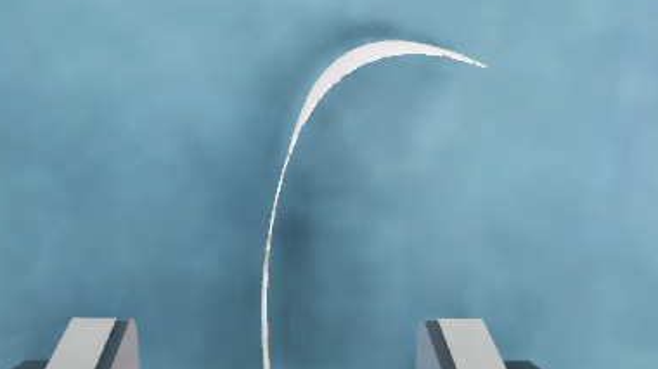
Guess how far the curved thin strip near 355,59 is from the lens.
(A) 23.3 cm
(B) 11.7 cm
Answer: (B) 11.7 cm
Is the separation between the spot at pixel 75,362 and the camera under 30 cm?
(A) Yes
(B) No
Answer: (A) Yes
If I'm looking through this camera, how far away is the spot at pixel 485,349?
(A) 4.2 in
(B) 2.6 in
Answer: (A) 4.2 in
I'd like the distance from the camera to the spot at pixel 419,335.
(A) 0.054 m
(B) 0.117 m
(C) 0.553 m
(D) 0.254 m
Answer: (B) 0.117 m
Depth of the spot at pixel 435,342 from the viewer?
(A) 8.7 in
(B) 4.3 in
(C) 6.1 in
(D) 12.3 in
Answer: (B) 4.3 in
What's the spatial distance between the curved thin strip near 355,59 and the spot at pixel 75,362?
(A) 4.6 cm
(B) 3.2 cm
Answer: (A) 4.6 cm
